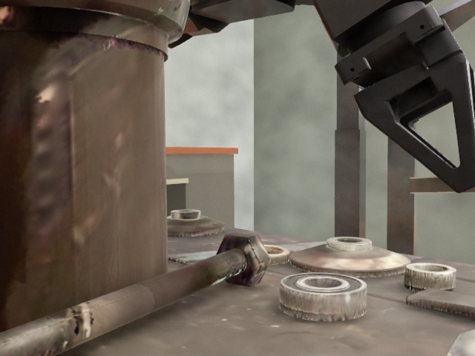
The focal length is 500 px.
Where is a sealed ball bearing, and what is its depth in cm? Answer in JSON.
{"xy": [333, 305], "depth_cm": 21.6}
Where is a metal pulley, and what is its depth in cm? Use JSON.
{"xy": [194, 224], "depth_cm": 45.5}
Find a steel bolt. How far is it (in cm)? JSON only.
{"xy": [66, 325], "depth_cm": 17.2}
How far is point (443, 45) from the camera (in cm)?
28.8
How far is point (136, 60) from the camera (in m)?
0.221
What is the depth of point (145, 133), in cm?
22.7
